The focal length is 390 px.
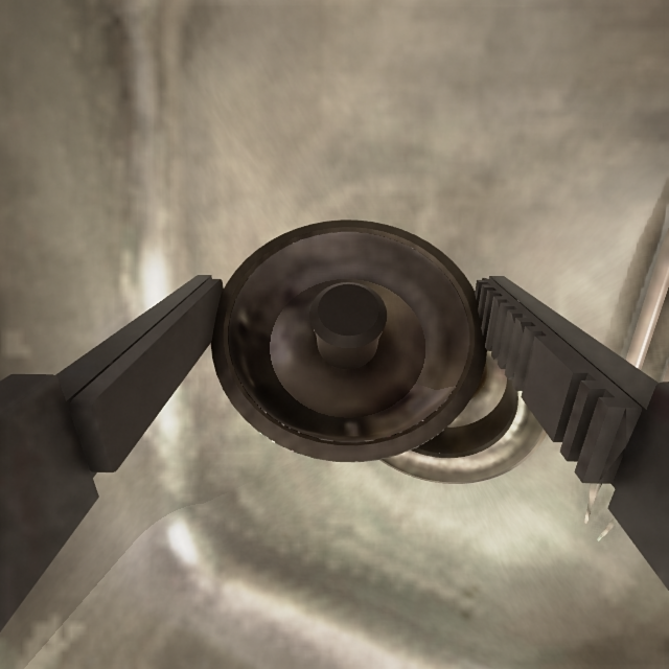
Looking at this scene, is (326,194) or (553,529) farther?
(553,529)

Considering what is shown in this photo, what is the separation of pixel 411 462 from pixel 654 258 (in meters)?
0.135

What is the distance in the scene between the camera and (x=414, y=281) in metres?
0.106

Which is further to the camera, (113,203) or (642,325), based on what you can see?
(113,203)

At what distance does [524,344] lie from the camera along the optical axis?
2.67 inches

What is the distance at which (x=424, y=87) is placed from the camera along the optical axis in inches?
5.19

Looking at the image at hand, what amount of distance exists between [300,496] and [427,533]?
7.4cm

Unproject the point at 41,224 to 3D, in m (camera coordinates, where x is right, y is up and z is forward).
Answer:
(-0.108, 0.041, 0.143)

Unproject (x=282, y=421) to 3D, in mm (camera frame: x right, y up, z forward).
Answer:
(-11, -18, 82)

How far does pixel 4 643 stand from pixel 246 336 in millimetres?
192

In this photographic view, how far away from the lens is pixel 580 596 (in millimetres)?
190

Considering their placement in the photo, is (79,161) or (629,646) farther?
(629,646)

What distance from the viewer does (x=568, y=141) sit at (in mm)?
126

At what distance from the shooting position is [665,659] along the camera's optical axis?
0.598 feet

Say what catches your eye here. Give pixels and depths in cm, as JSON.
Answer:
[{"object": "metal sink strainer", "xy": [314, 296], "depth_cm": 10.8}]

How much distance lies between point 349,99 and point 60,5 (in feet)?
0.336

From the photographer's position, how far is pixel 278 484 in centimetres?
23.2

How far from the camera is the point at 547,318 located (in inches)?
2.78
